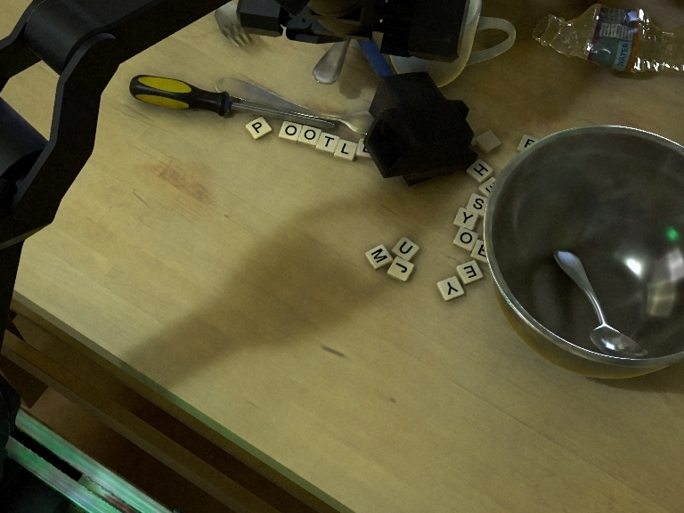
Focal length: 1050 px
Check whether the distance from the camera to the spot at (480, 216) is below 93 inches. Yes
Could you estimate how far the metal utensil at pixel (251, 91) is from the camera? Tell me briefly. 40.2 inches, roughly.
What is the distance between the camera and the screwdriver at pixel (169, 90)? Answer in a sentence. It's 39.1 inches away.
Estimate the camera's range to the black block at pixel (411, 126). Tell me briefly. 36.7 inches from the camera.
